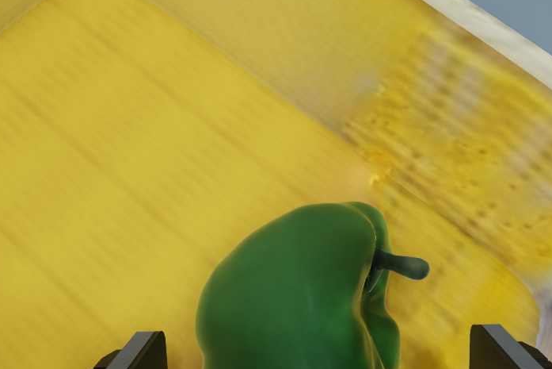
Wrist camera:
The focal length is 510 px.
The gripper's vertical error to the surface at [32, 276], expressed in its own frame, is 0.6 cm up.
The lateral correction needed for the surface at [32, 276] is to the left.
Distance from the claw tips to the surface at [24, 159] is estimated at 15.4 cm.
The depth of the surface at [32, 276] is 20.2 cm.
